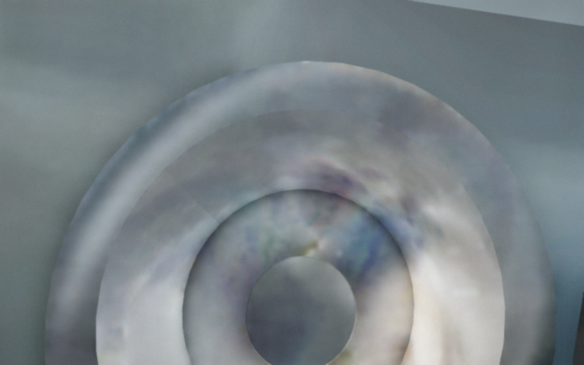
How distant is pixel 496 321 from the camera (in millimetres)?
79

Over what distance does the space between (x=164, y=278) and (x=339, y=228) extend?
0.100 ft

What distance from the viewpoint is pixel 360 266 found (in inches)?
4.09

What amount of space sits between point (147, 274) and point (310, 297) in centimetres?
2.8

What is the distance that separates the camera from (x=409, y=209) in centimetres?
9.4

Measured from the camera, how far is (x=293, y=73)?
8.3 cm

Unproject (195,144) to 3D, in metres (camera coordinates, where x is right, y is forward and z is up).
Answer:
(-0.013, 0.081, 0.005)

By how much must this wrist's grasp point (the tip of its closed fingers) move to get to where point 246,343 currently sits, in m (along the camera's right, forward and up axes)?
(-0.006, 0.014, -0.005)

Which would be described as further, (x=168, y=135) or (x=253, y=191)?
(x=253, y=191)

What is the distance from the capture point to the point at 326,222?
0.10 meters

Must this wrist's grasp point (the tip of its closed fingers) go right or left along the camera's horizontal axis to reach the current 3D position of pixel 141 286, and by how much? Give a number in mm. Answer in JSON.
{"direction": "left", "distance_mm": 20}

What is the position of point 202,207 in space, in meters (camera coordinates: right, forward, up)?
(-0.014, 0.096, -0.004)

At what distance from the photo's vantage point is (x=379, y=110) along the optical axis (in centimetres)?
8.2

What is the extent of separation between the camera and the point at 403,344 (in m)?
0.10

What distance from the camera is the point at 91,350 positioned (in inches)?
3.03

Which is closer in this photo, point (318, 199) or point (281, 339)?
point (281, 339)

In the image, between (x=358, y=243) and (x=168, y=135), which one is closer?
(x=168, y=135)

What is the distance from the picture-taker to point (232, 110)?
82 mm

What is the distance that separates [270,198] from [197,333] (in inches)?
1.01

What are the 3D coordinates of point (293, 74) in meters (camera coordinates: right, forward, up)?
(0.000, 0.083, 0.015)

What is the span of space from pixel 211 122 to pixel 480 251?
4.0 cm

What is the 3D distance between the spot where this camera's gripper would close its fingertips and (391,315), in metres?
0.02

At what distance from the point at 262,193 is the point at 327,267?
0.03 m
